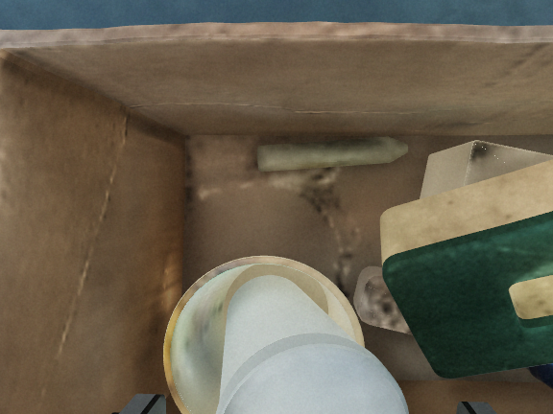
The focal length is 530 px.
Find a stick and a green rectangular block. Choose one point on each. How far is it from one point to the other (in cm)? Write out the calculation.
Stick: at (314, 157), depth: about 25.1 cm
Green rectangular block: at (488, 248), depth: about 16.3 cm
Difference in the image plane: about 6.3 cm
Depth difference = 25.1 - 16.3 = 8.8 cm
Straight-line distance = sqrt(difference in the image plane^2 + depth difference^2) = sqrt(6.3^2 + 8.8^2) = 10.8 cm
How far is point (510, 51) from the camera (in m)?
0.119
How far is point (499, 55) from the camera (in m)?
0.121
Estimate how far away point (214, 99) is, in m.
0.171
